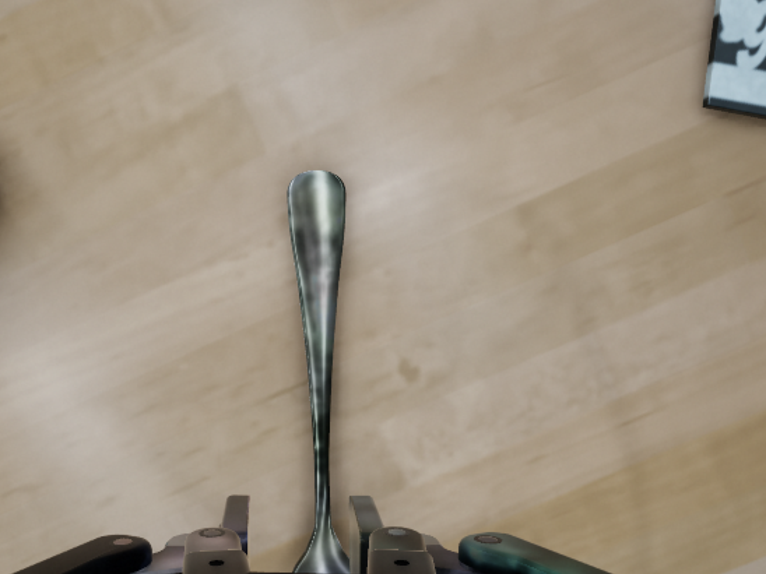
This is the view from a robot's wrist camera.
Describe the move, relative to the hand, that would put the fingertips at the metal fork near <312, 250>.
A: right by 5 mm, down by 83 mm, forward by 58 mm
B: right by 5 mm, up by 83 mm, forward by 58 mm
-> B
Right or left: which way to slide the gripper toward pixel <478, 510>?
A: right
B: left
-> A
How far must I push the gripper forward so the fingertips line up with pixel <478, 510>?
A: 103 mm
B: 63 mm
C: 272 mm
D: 167 mm
-> B
